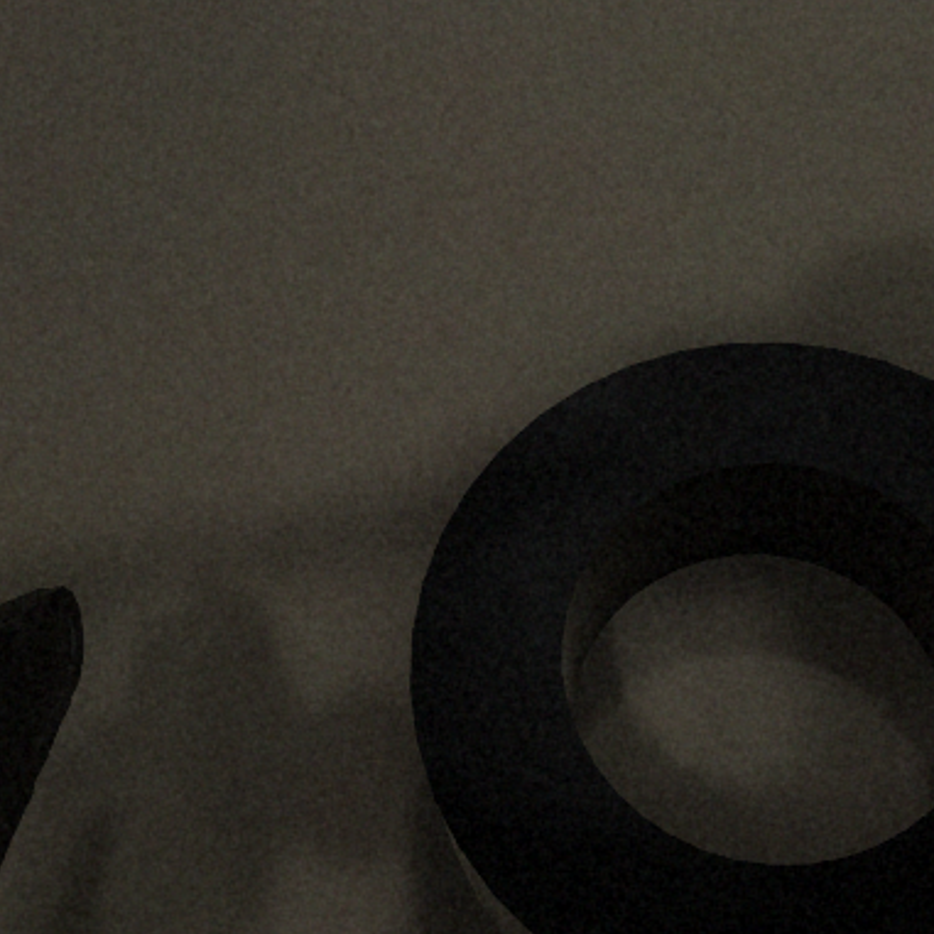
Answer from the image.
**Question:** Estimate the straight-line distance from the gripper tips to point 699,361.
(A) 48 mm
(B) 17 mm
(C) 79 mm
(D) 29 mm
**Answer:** B

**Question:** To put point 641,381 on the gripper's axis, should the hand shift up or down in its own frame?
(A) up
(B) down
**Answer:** A

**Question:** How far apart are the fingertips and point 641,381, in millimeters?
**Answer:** 16 mm.

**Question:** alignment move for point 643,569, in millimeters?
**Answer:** 4 mm to the left, 4 mm down.

